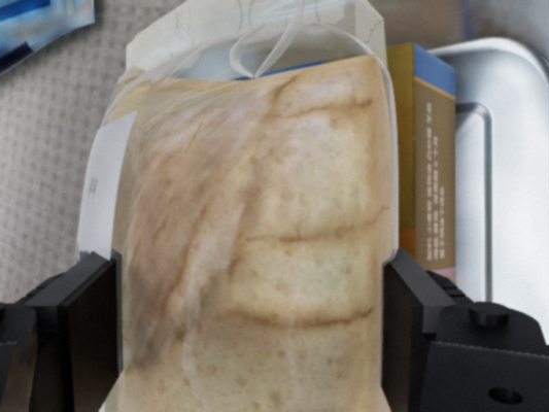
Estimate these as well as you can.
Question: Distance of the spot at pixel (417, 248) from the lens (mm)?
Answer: Estimated at 135 millimeters.

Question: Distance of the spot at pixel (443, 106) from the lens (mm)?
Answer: Estimated at 149 millimeters.

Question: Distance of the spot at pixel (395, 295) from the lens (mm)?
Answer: Estimated at 89 millimeters.

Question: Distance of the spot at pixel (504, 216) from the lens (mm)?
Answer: Estimated at 150 millimeters.

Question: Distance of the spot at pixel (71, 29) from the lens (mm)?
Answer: Estimated at 271 millimeters.

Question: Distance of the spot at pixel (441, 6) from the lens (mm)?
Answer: Estimated at 150 millimeters.

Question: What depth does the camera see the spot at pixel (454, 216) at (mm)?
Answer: Its depth is about 155 millimeters.

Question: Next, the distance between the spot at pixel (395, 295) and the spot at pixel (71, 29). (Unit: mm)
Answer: roughly 240 millimeters

